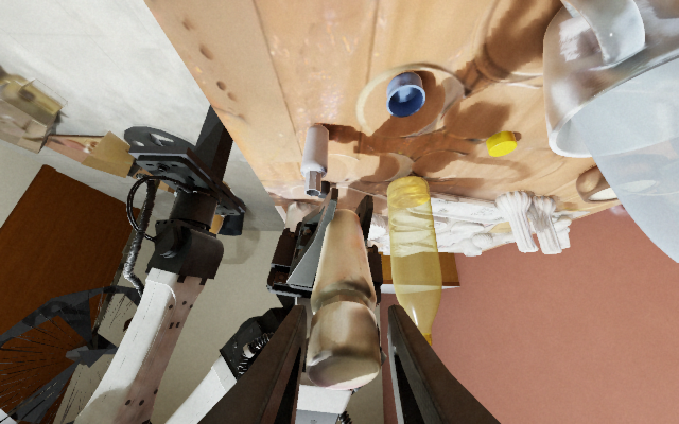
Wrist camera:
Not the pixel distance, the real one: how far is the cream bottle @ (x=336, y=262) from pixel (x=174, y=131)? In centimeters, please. I'd say 179 cm.
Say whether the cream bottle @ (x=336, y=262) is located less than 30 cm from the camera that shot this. Yes.
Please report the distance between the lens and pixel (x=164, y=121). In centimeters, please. About 133 cm from the camera.
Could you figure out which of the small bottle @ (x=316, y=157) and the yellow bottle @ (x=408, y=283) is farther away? I'd go with the yellow bottle.
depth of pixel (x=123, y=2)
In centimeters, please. That's 80 cm.
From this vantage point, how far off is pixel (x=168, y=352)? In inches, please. Looks like 12 in.
